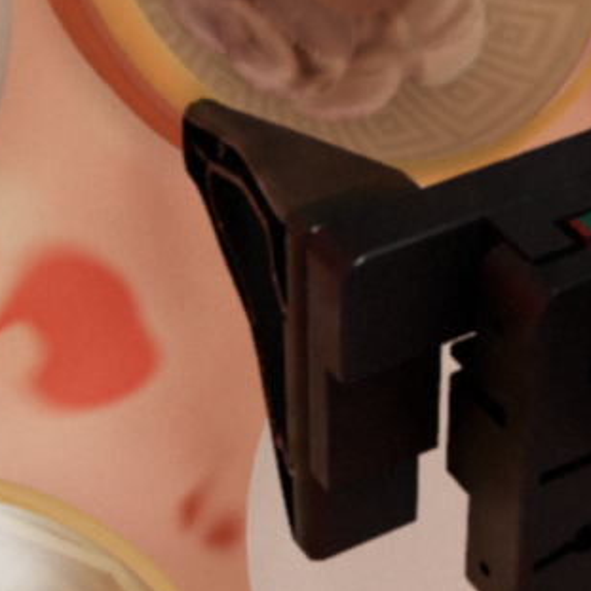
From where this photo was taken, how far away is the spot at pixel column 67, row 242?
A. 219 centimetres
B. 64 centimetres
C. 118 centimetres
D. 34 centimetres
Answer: D
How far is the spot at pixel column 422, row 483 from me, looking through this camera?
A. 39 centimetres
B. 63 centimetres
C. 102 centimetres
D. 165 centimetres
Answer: A
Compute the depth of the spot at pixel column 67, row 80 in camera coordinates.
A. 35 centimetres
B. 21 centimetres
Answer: A
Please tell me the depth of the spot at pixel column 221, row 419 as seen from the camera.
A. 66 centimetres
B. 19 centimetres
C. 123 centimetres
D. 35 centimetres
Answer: D
